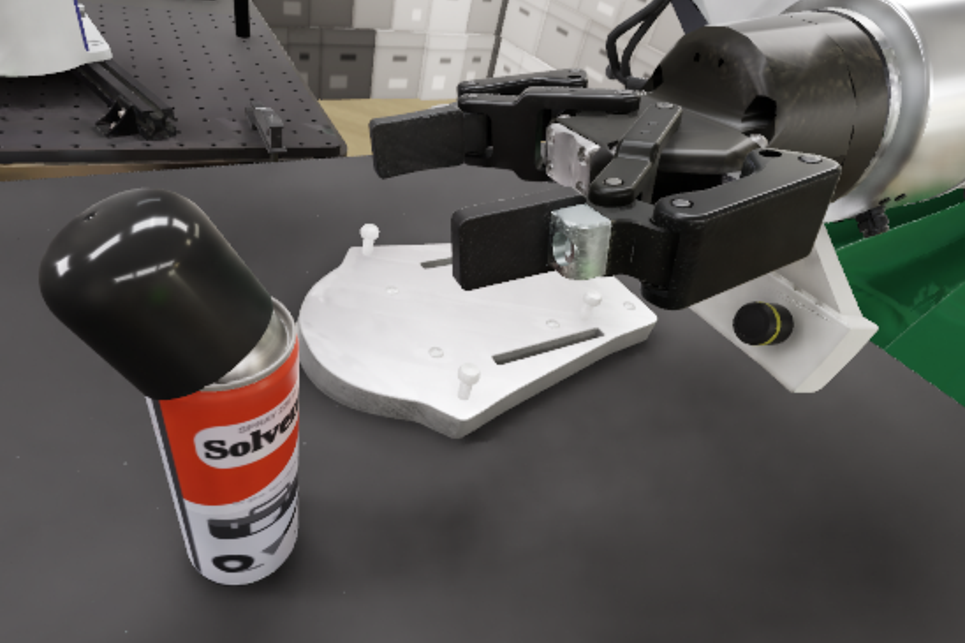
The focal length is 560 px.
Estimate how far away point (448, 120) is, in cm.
22.0
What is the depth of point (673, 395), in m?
0.419
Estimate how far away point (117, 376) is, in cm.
34.2
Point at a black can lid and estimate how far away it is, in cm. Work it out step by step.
Position in the image: (168, 288)
Opposite edges: (95, 352), (218, 229)
Size in pixels = sqrt((218 - 95)**2 + (352 - 229)**2) = 174 px
Actual size ~ 4.9 cm
Depth = focal length * actual size / size in pixels = 560 * 4.9 / 174 = 15.8 cm
